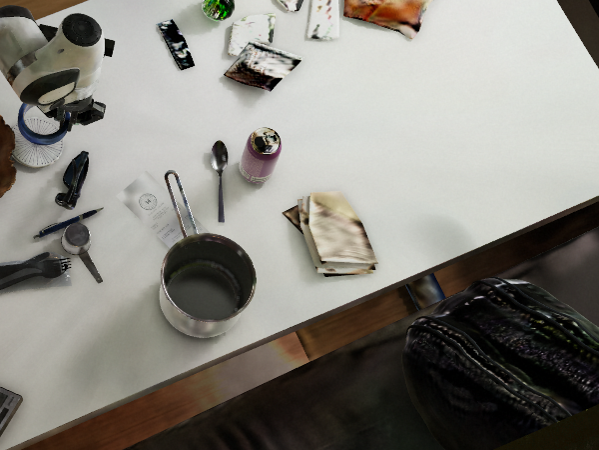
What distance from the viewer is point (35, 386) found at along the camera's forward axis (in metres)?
3.92

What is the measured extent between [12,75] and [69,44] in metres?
0.11

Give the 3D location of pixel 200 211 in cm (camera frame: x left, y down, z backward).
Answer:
(18.5, -2.5, -412.1)

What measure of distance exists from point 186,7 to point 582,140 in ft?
2.67

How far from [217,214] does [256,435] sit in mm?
426

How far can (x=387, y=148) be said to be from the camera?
13.926ft

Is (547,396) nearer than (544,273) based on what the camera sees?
Yes

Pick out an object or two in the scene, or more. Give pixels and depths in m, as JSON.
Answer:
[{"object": "blue ring", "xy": [55, 138], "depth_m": 4.049}, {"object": "purple soda can", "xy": [270, 145], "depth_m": 4.070}, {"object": "silver metal pot", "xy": [211, 298], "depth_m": 4.048}, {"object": "white sachet", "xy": [325, 25], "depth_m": 4.329}]

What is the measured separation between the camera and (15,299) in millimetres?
3985

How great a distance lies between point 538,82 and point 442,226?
38.5cm

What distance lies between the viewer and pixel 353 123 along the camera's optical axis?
167.51 inches

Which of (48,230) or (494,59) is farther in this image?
(494,59)

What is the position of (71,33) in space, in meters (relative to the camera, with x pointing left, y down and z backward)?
(0.386, -0.323, -3.748)

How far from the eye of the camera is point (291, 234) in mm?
4133

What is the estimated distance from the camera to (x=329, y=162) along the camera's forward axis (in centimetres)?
421.1

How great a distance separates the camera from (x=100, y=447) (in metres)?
4.67

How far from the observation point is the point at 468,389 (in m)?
4.00
